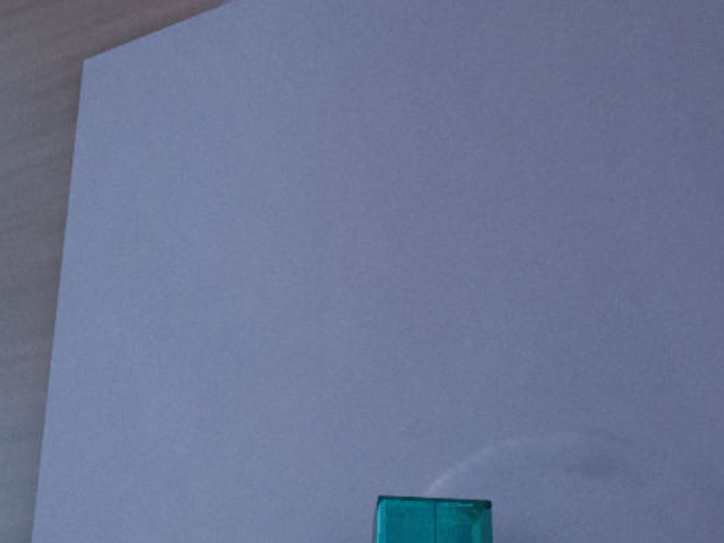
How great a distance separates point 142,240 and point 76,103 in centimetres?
7.2

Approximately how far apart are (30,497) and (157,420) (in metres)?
0.05

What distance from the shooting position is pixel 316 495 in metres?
0.21

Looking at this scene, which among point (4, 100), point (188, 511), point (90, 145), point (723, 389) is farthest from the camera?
point (4, 100)

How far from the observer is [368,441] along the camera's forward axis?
0.674 feet

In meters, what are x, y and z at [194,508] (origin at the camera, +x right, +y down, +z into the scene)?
(-0.044, 0.062, 0.221)

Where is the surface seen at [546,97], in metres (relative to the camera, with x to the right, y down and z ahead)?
(0.046, -0.044, 0.216)

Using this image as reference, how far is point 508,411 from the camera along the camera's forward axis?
192mm

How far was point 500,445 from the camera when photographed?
0.19 m

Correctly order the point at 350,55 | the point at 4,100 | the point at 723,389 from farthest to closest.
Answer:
the point at 4,100 > the point at 350,55 > the point at 723,389

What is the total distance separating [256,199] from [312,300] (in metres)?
0.04

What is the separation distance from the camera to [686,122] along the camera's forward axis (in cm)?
19.7

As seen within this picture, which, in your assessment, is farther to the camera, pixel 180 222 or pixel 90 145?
pixel 90 145

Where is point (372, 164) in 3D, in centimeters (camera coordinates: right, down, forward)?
(0.3, -2.9, 23.3)

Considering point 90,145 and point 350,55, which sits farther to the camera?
point 90,145

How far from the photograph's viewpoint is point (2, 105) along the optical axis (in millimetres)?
321

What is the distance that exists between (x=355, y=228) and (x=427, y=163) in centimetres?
2.5

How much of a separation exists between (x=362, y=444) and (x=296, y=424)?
2.0 cm

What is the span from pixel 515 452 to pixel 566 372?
0.02 meters

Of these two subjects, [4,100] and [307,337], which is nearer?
[307,337]

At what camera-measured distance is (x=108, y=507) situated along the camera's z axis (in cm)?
23.4

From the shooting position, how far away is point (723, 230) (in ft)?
0.61

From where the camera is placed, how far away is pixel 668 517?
0.17 m
